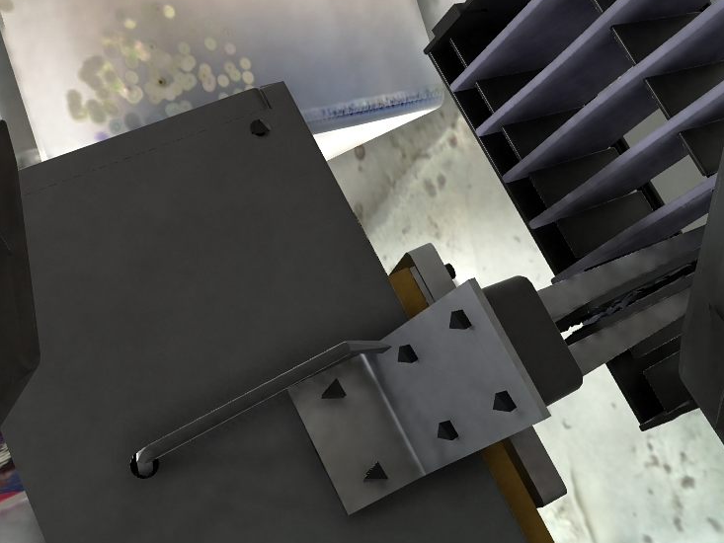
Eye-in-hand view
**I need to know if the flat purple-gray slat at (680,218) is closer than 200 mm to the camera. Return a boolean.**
false

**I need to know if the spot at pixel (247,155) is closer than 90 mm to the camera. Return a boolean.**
false

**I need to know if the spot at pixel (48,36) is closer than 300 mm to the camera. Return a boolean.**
true

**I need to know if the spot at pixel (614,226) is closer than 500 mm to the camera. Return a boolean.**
true

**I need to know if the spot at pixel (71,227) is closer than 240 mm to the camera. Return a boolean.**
true

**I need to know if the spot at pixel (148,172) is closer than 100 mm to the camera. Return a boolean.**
false

